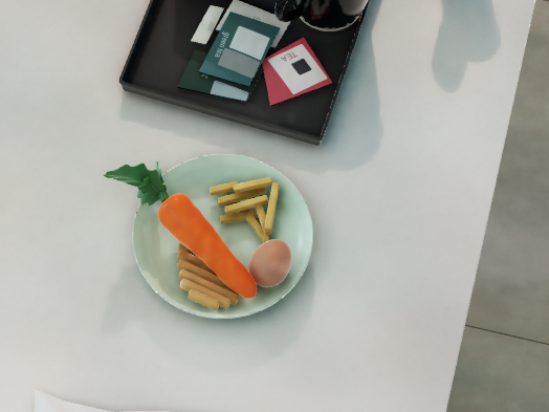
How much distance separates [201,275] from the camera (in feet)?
6.947

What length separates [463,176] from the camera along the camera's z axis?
219.8cm

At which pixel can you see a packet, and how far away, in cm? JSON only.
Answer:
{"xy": [242, 55], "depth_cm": 224.2}

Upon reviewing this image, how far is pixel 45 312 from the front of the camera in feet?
6.955

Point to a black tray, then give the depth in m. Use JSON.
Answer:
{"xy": [300, 117], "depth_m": 2.221}

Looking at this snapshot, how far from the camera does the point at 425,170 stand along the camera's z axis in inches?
86.62

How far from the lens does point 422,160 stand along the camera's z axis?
86.82 inches

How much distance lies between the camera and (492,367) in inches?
118.47

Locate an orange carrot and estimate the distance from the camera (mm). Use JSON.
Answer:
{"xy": [179, 221], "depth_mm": 2100}

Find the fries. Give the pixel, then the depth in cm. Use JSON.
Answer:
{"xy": [265, 230], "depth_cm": 213.7}

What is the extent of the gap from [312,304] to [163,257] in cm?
16.8

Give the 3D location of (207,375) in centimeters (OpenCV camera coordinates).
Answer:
(-7.0, 17.8, 209.3)

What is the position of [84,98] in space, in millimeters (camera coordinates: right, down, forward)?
(-213, -121, 2230)

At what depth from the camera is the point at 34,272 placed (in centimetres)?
214.0

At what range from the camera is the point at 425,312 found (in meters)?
2.128
